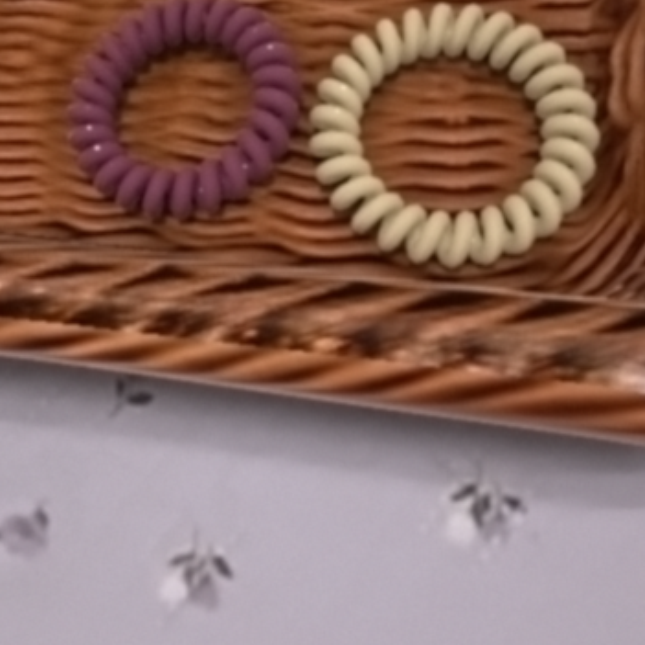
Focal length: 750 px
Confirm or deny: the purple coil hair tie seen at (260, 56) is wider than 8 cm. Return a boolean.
false
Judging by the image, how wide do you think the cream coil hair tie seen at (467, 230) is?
Looks like 5.4 cm.
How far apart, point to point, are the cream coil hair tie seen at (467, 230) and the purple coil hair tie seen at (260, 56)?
5.6 cm
